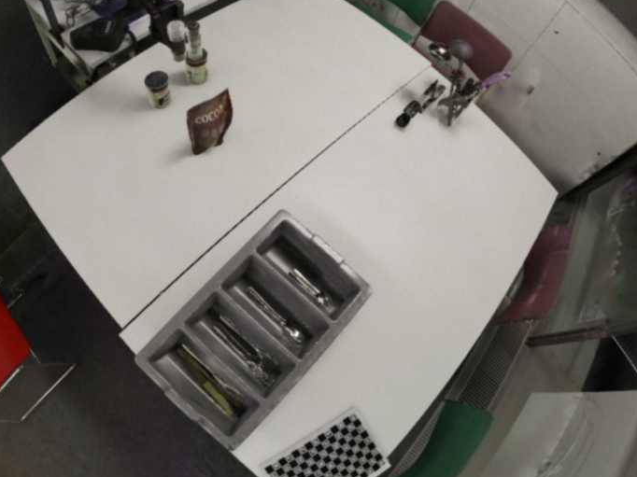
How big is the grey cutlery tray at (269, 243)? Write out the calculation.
Real size ≈ 52.7 cm
Edge pixels: (180, 408), (331, 248)
Size in pixels = sqrt((331 - 180)^2 + (408 - 248)^2) = 220 px
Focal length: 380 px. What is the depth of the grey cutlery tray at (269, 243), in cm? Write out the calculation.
Distance = focal length * real size / size in pixels = 380 * 52.7 / 220 = 91.0 cm
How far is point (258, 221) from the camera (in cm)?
104.2
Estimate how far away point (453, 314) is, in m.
1.04
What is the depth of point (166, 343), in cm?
84.3
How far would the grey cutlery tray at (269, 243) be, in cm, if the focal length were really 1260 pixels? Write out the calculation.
Distance = focal length * real size / size in pixels = 1260 * 52.7 / 220 = 301.8 cm
